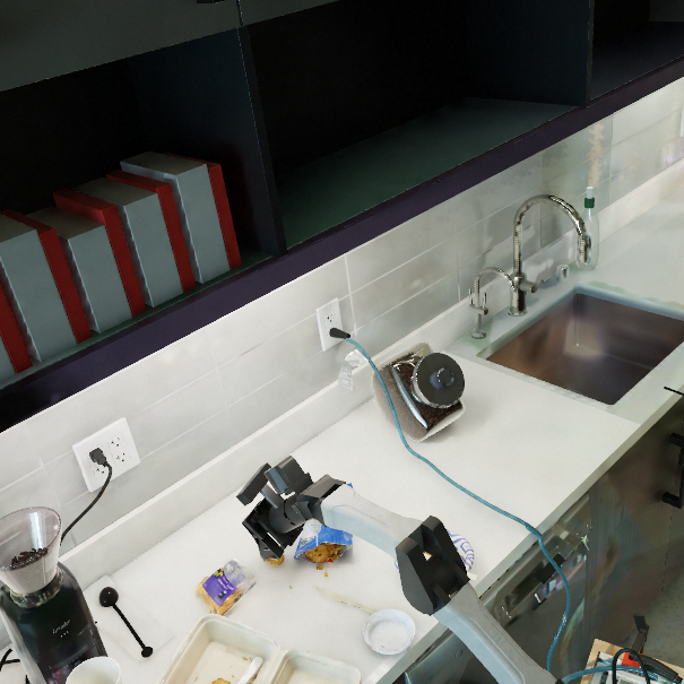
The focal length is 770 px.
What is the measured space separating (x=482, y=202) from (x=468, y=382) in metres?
0.505

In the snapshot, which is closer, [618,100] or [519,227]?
[618,100]

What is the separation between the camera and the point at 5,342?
98.1 centimetres

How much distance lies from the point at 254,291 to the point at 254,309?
0.468m

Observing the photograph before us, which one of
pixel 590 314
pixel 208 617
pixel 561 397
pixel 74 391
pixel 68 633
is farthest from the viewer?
pixel 590 314

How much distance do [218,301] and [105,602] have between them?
72.4 cm

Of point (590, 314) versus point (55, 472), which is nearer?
point (55, 472)

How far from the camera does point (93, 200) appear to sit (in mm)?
1065

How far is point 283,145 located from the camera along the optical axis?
157.7 centimetres

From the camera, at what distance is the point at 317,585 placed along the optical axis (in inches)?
58.45

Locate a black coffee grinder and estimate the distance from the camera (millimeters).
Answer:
(25, 624), 1225 millimeters

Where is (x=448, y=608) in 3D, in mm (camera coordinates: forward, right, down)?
(1179, 164, 412)

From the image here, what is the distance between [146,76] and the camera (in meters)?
1.273

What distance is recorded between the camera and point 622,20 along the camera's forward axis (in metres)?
2.338

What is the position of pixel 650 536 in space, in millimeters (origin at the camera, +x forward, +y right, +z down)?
(2136, 858, 541)

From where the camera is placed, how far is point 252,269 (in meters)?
1.196

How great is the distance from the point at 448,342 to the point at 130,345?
4.138 feet

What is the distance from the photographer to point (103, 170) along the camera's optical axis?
1321 mm
